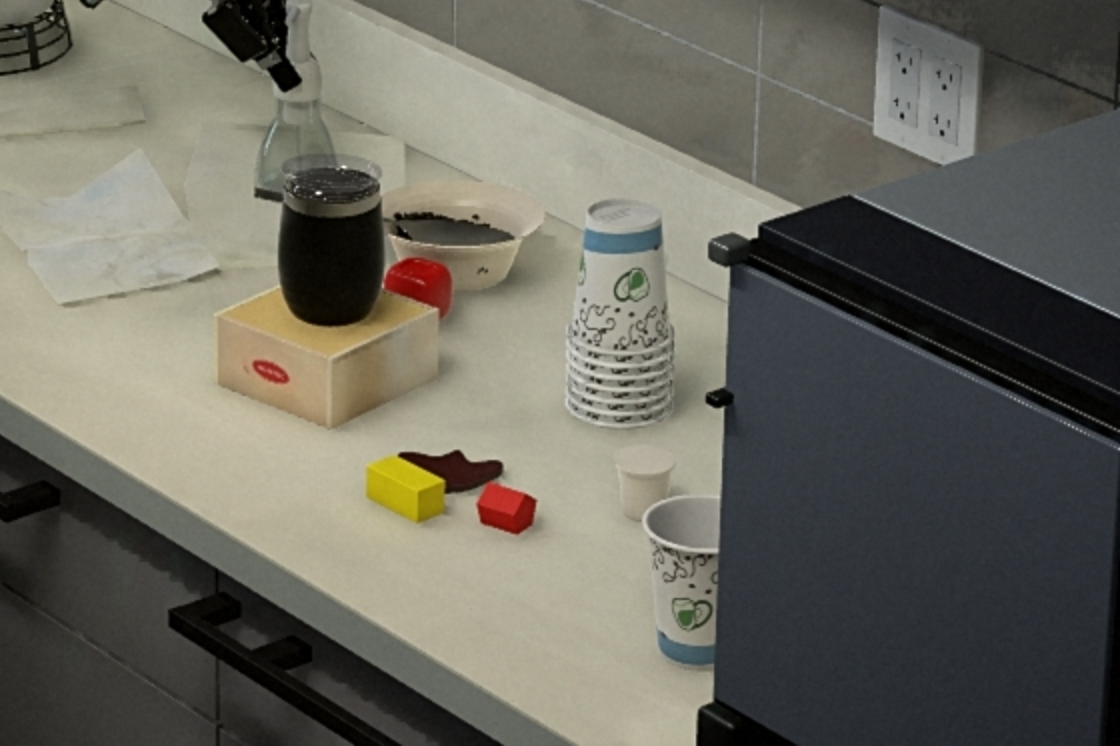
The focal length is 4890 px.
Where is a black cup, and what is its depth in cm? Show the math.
Pixel: (337, 287)
Opposite edges: (278, 255), (386, 255)
Span in the image = 386 - 278 = 108 px
True span ≈ 8.6 cm
Depth = focal length × true span / span in the image = 4890 × 8.6 / 108 = 389.4 cm
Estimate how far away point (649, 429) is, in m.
3.914
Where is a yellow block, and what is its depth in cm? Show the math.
Pixel: (403, 485)
Opposite edges: (366, 469), (443, 508)
Span in the image = √((443 - 366)² + (508 - 469)²) = 86 px
True span ≈ 6.8 cm
Depth = focal length × true span / span in the image = 4890 × 6.8 / 86 = 386.7 cm
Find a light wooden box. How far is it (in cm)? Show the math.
Pixel: (271, 367)
Opposite edges: (214, 356), (437, 360)
Span in the image = √((437 - 214)² + (360 - 356)²) = 223 px
True span ≈ 18.2 cm
Depth = focal length × true span / span in the image = 4890 × 18.2 / 223 = 399.1 cm
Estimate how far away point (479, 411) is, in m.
3.940
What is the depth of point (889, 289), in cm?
310.1
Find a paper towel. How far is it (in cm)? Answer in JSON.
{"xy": [51, 121], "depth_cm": 447.9}
